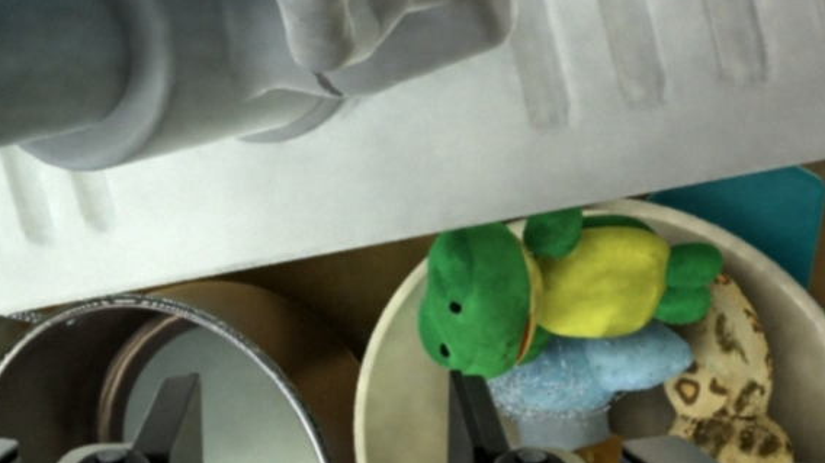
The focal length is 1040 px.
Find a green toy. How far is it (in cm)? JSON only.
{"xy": [468, 325], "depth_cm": 23.5}
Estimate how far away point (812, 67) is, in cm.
18.9
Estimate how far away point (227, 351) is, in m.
0.346
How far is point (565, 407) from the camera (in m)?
0.272
